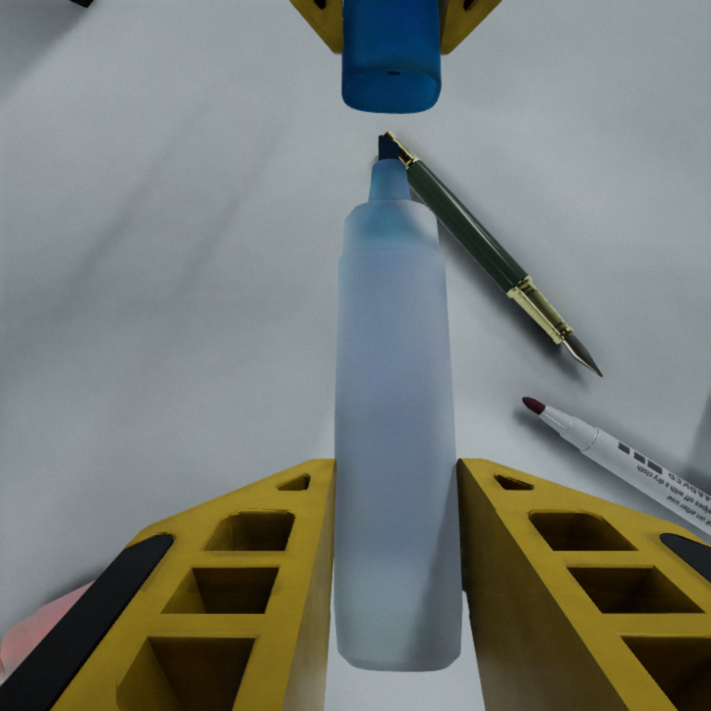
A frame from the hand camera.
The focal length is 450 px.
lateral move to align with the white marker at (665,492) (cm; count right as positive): +10.5
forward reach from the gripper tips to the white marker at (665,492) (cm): 4.8
